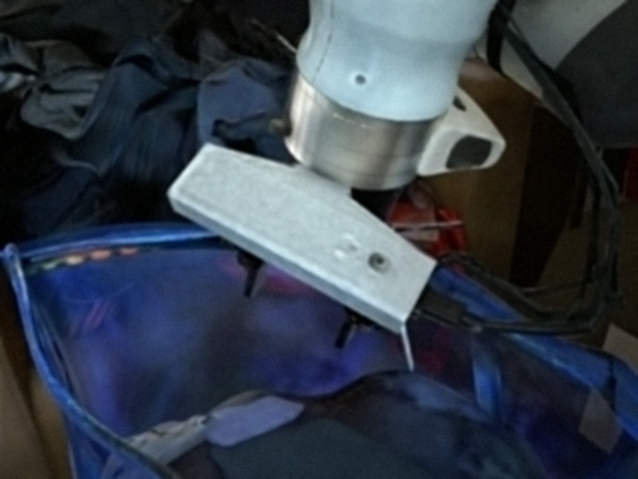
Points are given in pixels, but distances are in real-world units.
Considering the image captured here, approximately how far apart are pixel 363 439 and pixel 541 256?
1.140 metres

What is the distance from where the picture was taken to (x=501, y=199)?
77.2 cm

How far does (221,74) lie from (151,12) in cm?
19.5

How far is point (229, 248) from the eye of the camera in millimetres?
424

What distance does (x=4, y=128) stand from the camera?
72.3 cm

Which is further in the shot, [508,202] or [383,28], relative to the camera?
[508,202]

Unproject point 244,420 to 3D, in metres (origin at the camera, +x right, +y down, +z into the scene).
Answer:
(-0.067, 0.164, 0.509)

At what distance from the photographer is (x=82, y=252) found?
43.3 centimetres

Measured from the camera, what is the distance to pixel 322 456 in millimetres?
467

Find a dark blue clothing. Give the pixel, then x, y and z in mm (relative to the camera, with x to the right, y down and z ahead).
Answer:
(132, 100), at (-215, -160, 649)

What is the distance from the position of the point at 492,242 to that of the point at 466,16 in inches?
23.49

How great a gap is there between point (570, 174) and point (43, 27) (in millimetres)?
1114

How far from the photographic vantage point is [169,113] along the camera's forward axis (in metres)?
0.663

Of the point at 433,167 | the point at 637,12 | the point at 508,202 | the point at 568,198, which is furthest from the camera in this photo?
the point at 568,198

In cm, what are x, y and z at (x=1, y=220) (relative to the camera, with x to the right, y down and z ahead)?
(-37.4, -2.3, 66.2)

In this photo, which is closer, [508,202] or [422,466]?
[422,466]

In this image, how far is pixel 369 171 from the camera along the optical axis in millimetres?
297

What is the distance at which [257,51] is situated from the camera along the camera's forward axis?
95.6 cm
